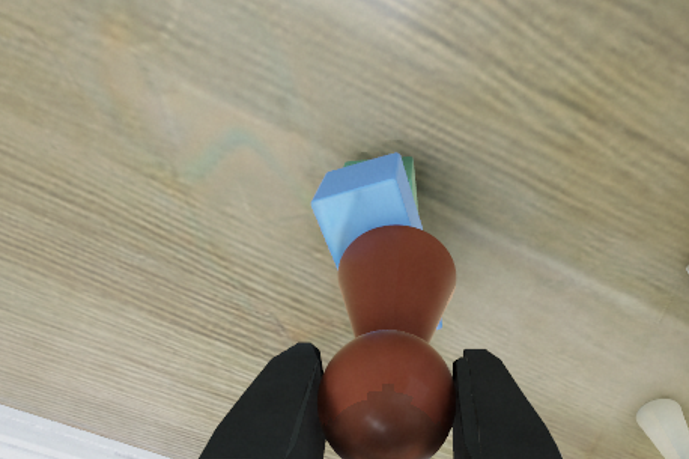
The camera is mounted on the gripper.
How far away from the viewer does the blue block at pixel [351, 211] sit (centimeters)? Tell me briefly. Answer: About 15.2 cm from the camera.
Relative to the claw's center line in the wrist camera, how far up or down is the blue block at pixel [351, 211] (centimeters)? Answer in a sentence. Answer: Offset is 2.5 cm up.
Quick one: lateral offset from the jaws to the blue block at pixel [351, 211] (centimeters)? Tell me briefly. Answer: Maybe 1.4 cm to the left.
